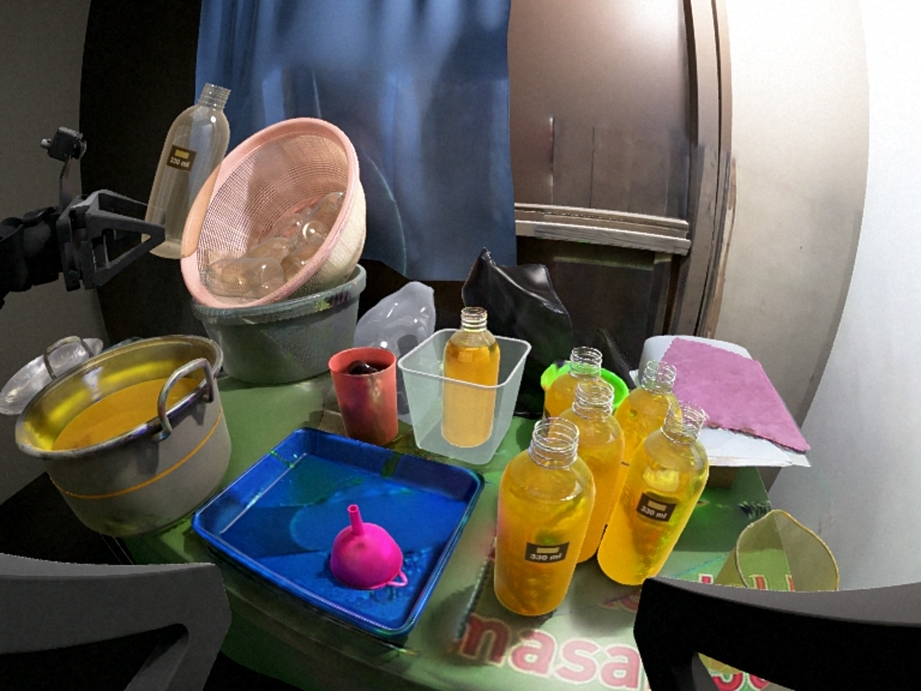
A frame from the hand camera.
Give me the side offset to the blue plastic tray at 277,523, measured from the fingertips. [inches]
6.9 to the left
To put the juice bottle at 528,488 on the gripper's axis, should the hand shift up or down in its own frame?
down
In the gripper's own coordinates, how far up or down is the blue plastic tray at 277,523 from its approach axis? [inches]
4.8 down
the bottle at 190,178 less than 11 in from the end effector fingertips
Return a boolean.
False
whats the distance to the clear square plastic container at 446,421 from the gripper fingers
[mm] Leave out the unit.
360
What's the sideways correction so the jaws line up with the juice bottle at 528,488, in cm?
4.6 to the right
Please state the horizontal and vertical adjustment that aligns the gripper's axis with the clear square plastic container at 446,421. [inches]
0.3 to the left; 0.9 down
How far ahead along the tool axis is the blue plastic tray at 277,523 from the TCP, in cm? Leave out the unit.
28.3
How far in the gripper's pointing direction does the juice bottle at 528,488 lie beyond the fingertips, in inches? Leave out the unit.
6.4
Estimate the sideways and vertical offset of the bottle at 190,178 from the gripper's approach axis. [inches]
9.0 to the left; 7.8 up
